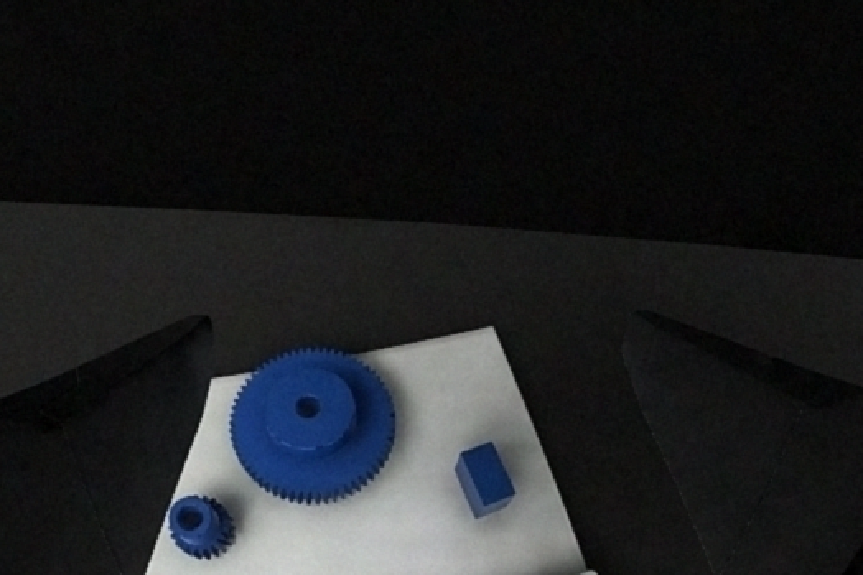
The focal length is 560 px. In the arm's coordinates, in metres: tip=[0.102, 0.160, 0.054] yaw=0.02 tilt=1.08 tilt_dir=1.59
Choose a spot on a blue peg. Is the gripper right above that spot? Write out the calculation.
Blue peg: at (475, 463)
Spot straight below the gripper: (403, 495)
Gap right in the image ≈ 0.023 m
Gap up in the image ≈ 0.003 m
Image right, in the arm's axes = (cos(yaw), sin(yaw)) = (cos(0.02), sin(0.02)) = (1.000, 0.020)
Image up, in the arm's axes = (-sin(yaw), cos(yaw)) = (-0.020, 1.000)
Move = gap right × image right + gap up × image up = 0.023 × (1.000, 0.020) + 0.003 × (-0.020, 1.000) = (0.023, 0.003) m
Goal = tip + move = (0.102, 0.160) + (0.023, 0.003) = (0.125, 0.163) m
Length of the move = √(0.023² + 0.003²) = 0.023 m
Lined up (within 0.02 m)? 0.023 ≥ 0.02, so no
